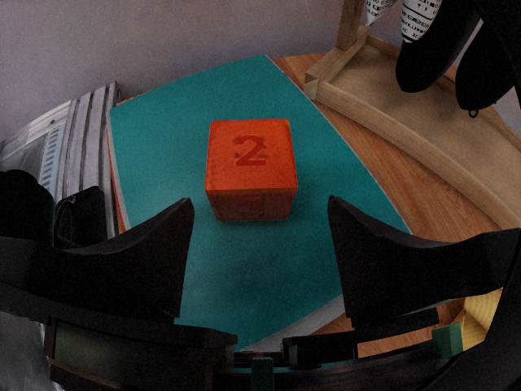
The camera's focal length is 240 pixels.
1. Does the end effector have to travel left to line up with the orange cube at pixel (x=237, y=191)? Reply YES or NO.
YES
2. Tell me the along-axis distance from the gripper's tips to the spot at pixel (x=322, y=153). Use cm. Roughly is fine. Tell me briefly.
Approximately 9 centimeters.
3. In this image, is the spot at pixel (x=426, y=157) less than 9.6 centimeters from the tips of the fingers? Reply YES or NO.
NO
4. How far is the spot at pixel (x=73, y=157) from the end effector fingertips? Use cm. Roughly is fine. Tell me briefly.
Close to 28 centimeters.
5. Determine whether the gripper is lined up with the spot at pixel (x=322, y=153) to a tolerance of 4 centimeters. Reply YES or NO.
NO
6. Find the depth of the orange cube. Use cm. Roughly is fine. Answer in a sentence.
It's about 16 centimeters away.
